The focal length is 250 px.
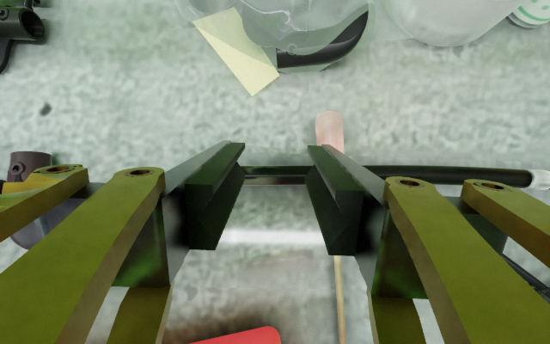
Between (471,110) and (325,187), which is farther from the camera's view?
(471,110)

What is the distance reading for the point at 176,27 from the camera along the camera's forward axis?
201mm

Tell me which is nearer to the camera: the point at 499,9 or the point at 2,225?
the point at 2,225

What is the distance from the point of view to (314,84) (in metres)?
0.20

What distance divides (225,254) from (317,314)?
0.08 m

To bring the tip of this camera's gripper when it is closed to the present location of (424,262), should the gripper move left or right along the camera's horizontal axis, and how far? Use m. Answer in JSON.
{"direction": "right", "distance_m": 0.018}

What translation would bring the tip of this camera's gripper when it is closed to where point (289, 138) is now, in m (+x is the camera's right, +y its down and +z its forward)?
(0.011, -0.021, 0.062)

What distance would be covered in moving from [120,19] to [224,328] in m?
0.25

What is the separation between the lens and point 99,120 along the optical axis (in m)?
0.19

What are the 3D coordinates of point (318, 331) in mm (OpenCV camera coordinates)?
(31, 115, 178)

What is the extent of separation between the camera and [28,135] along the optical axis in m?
0.19

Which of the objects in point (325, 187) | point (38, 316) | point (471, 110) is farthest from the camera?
point (471, 110)

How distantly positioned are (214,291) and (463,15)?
265 mm

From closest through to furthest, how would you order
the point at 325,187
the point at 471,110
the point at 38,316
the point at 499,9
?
1. the point at 38,316
2. the point at 325,187
3. the point at 499,9
4. the point at 471,110

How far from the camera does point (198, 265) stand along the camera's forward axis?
18.0cm

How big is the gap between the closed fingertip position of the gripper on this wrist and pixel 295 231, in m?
0.07

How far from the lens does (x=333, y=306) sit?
0.18 metres

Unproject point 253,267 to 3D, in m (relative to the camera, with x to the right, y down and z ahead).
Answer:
(-0.016, 0.070, 0.182)

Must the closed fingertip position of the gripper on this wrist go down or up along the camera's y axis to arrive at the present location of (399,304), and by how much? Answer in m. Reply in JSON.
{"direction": "down", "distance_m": 0.035}

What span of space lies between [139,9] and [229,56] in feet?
0.28

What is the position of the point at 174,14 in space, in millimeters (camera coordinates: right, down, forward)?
(-82, -130, 203)

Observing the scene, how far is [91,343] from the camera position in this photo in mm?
172

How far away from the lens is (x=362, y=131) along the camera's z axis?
7.76 inches

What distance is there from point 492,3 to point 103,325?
0.34 metres

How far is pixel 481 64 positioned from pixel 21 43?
37.5 cm

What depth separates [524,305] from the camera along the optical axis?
0.86 inches
